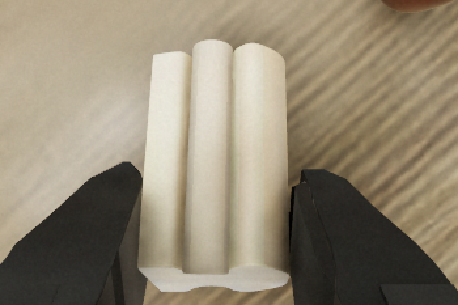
How long is the thin wooden stick @ x=206, y=214, as best you can tell?
4.7 cm
From this vantage point, how far off is the thin wooden stick @ x=206, y=214?
8.1 cm
